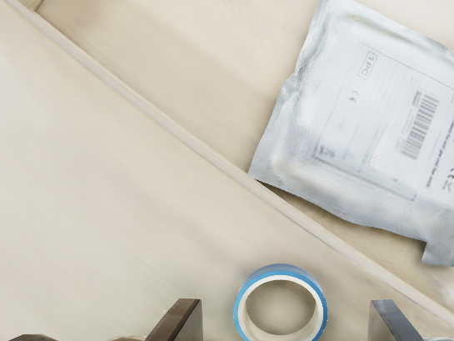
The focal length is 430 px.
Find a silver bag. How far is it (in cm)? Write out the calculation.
Position in the image: (427, 131)
Opposite edges: (345, 220), (434, 41)
Size in pixels = sqrt((434 - 345)^2 + (220 - 41)^2) = 200 px
Real size ≈ 15.0 cm
Depth = focal length * real size / size in pixels = 430 * 15.0 / 200 = 32.2 cm
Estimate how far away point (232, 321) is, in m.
0.16
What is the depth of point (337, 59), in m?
0.30
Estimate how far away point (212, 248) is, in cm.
15.9
